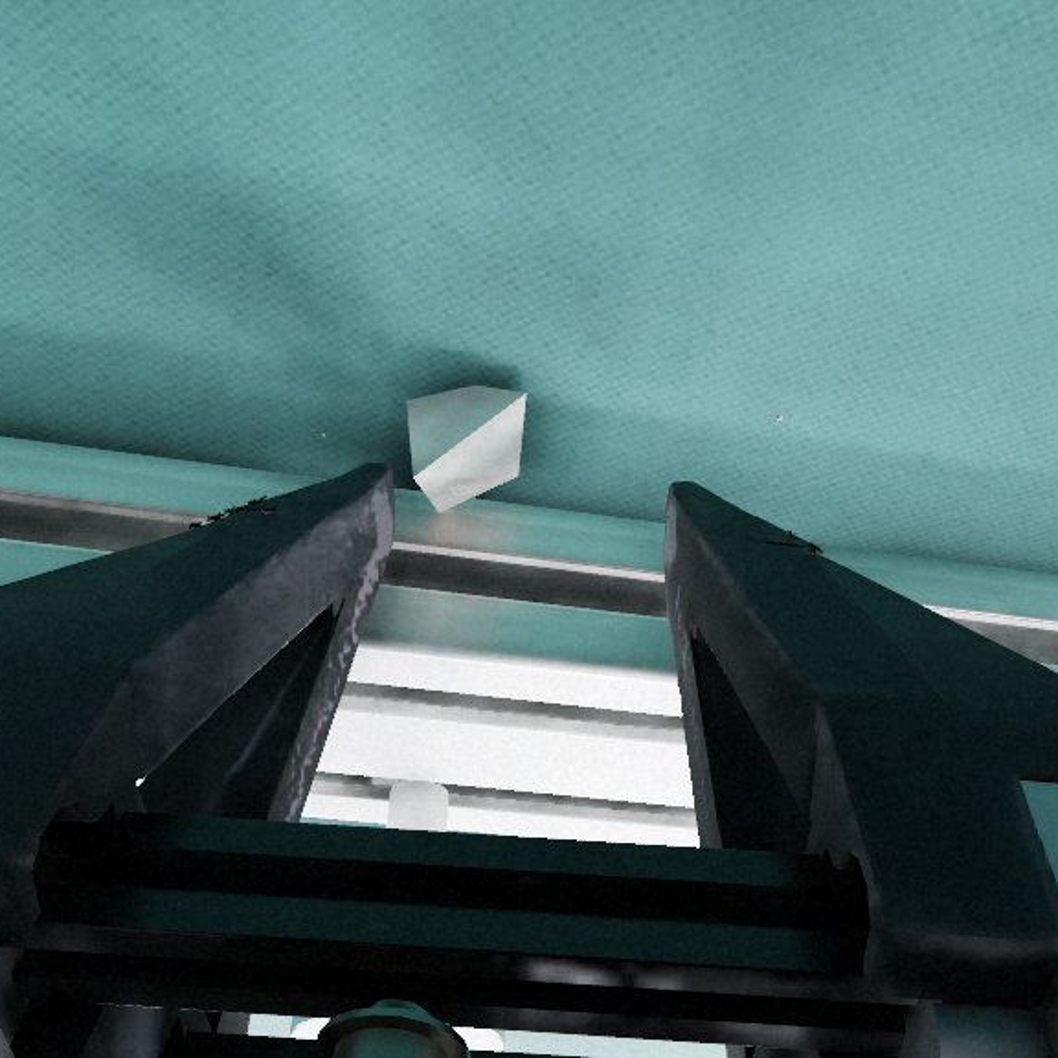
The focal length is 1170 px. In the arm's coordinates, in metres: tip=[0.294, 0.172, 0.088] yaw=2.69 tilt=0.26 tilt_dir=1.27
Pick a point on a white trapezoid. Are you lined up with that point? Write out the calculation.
White trapezoid: at (445, 425)
Spot straight below the gripper: (531, 416)
Gap right in the image ≈ -0.011 m
Gap up in the image ≈ 0.005 m
Image right, in the arm's axes = (cos(yaw), sin(yaw)) = (cos(2.69), sin(2.69)) = (-0.900, 0.436)
Image up, in the arm's axes = (-sin(yaw), cos(yaw)) = (-0.436, -0.900)
Move = gap right · image right + gap up · image up = -0.011 · (-0.900, 0.436) + 0.005 · (-0.436, -0.900) = (0.008, -0.009) m
Goal = tip + move = (0.294, 0.172) + (0.008, -0.009) = (0.302, 0.163) m
Length of the move = √(0.008² + (-0.009)²) = 0.012 m
Lined up (within 0.02 m)? 0.012 < 0.02, so yes
